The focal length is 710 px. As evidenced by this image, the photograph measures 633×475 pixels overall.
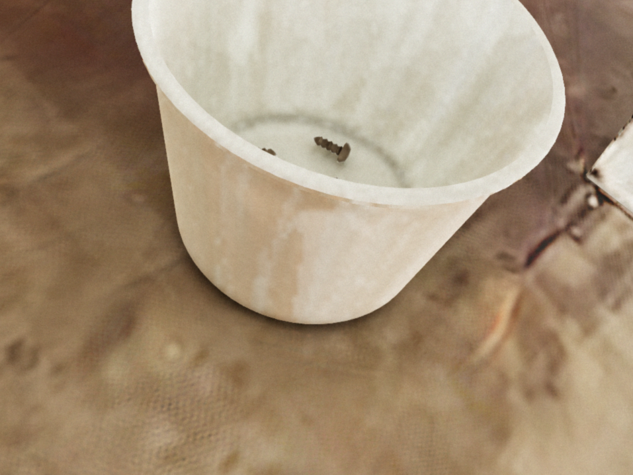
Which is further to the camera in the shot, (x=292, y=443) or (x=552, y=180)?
(x=552, y=180)

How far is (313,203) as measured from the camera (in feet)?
0.529

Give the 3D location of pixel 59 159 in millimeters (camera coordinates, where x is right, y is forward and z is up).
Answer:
(-86, 239, 26)

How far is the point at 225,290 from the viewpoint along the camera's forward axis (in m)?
0.217

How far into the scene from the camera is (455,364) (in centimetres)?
22.6

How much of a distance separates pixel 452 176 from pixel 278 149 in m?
0.063

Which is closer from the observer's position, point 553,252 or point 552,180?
point 553,252

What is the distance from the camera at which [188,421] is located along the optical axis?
0.195m

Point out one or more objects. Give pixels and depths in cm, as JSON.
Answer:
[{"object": "loose screw", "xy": [334, 148], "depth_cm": 25.6}]

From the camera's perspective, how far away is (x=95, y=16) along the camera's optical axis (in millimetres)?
287

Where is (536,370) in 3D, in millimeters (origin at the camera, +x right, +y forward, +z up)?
(71, 232, -43)

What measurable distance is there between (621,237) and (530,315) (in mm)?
64

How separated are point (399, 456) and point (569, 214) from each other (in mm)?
130

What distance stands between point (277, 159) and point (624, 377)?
15.4 centimetres

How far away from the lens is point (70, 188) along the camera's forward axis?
9.18 inches

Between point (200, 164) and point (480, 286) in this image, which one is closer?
point (200, 164)

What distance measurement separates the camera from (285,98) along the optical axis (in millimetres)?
262

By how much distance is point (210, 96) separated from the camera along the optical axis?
0.784ft
